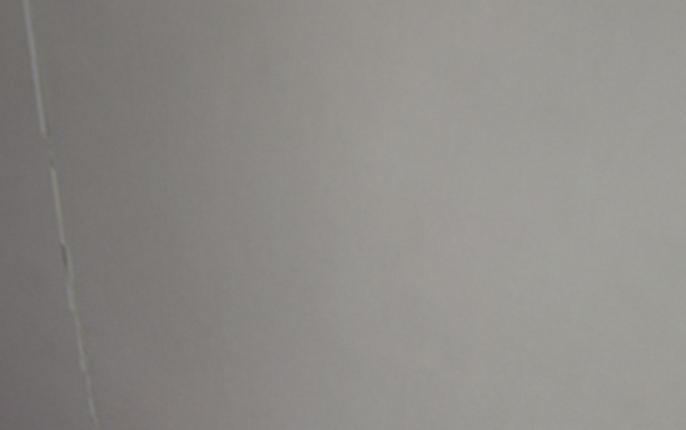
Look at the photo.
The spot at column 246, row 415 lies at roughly 72.3 cm from the camera.
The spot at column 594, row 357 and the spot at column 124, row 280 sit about 34.9 cm from each other.
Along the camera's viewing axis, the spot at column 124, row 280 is 71.5 cm out.
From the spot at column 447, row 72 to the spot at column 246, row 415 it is 34.3 cm.
